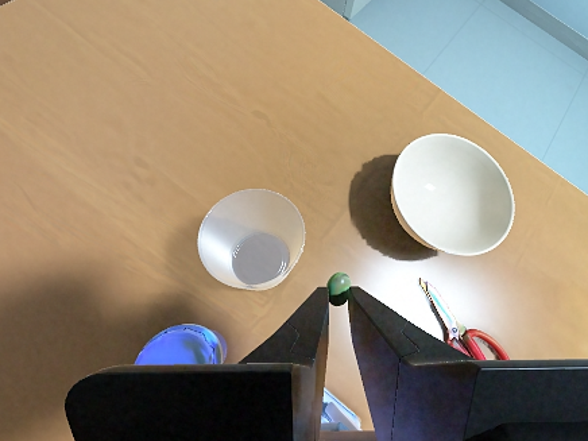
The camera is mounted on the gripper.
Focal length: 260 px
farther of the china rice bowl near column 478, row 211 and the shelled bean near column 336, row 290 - the china rice bowl
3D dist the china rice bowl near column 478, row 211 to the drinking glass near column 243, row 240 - 28 cm
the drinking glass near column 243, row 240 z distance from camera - 29 cm
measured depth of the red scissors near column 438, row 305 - 28 cm
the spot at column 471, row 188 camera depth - 30 cm
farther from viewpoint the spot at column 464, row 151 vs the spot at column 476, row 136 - the spot at column 476, row 136
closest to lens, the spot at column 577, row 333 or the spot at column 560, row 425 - the spot at column 560, row 425
